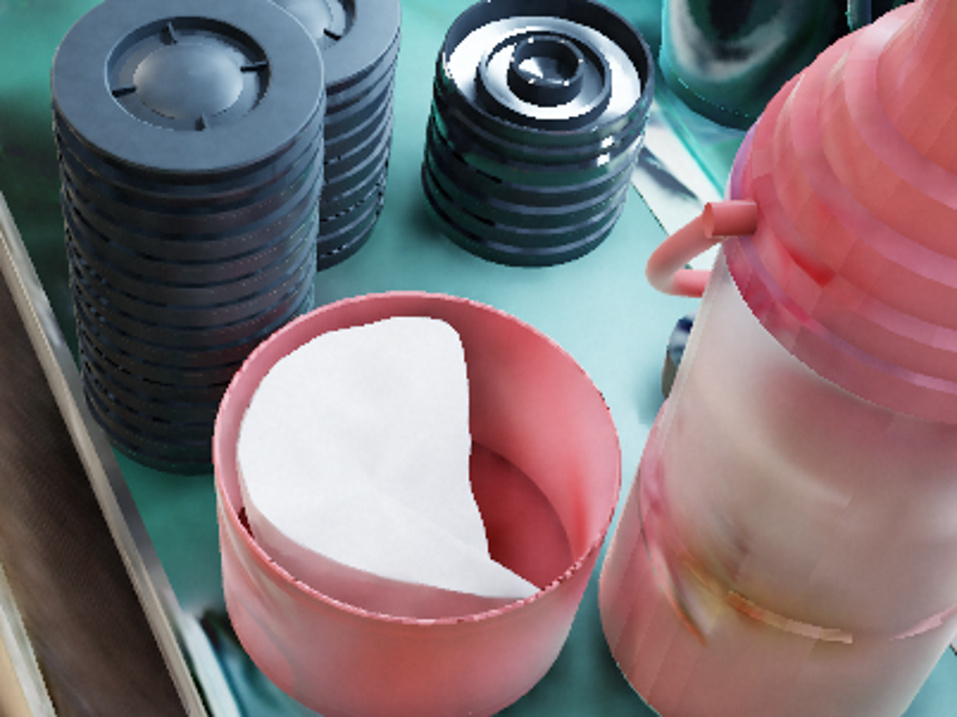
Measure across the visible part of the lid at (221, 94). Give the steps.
Physical size ≈ 11.0 cm
Edges: (52, 94), (326, 94)
Apparent size = 326 − 52 = 274 px
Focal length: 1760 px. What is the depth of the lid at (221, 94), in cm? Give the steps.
Distance = focal length × physical size ÷ apparent size = 1760 × 11.0 ÷ 274 = 70.7 cm
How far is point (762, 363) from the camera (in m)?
0.612
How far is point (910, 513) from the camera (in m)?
0.626
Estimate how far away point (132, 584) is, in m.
1.012
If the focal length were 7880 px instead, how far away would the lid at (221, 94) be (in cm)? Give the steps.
Distance = focal length × physical size ÷ apparent size = 7880 × 11.0 ÷ 274 = 316.4 cm
